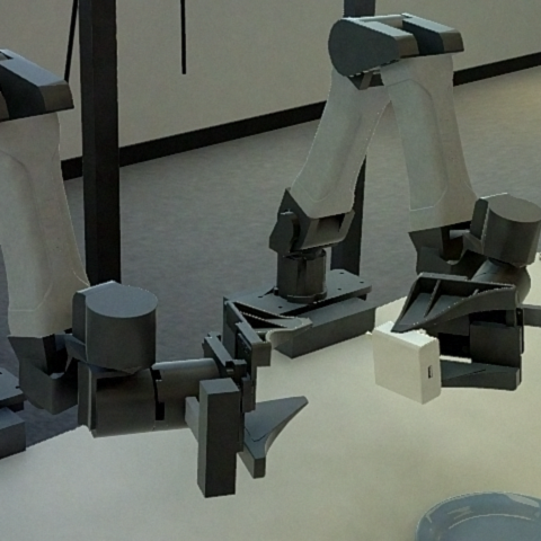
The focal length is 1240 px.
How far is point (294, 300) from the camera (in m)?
1.562
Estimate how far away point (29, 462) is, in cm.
126.7
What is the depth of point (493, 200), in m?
1.256
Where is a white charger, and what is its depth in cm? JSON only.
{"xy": [404, 364], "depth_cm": 113.1}
